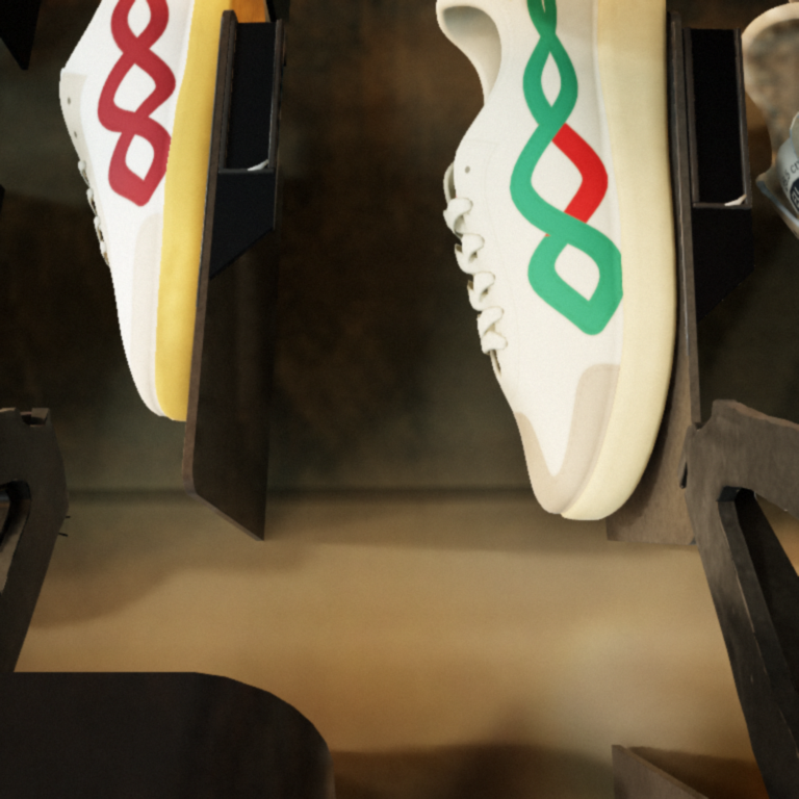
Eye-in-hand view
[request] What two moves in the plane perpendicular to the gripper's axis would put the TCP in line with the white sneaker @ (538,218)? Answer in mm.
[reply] 59mm to the right and 20mm down
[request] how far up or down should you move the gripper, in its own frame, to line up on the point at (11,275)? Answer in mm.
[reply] 82mm down
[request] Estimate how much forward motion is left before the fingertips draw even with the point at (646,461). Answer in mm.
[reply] 168mm
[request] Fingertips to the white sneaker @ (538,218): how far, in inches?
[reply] 8.7in
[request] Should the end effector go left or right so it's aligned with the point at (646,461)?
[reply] Right
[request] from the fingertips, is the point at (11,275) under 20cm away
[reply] No
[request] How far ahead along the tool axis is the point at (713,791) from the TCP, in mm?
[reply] 133mm
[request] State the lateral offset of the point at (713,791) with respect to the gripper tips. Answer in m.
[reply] 0.145m to the right
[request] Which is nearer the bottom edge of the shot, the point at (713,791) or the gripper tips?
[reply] The point at (713,791)
